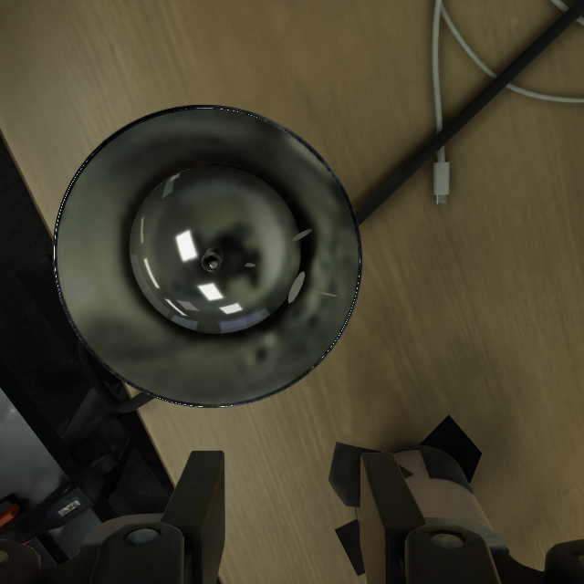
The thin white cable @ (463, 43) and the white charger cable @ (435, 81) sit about 1.2 inches from each other.
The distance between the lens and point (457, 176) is 16.2 inches.
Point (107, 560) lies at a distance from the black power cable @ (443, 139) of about 14.3 inches.
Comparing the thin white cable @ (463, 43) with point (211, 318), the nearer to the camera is point (211, 318).
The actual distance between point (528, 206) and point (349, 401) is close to 7.5 inches.
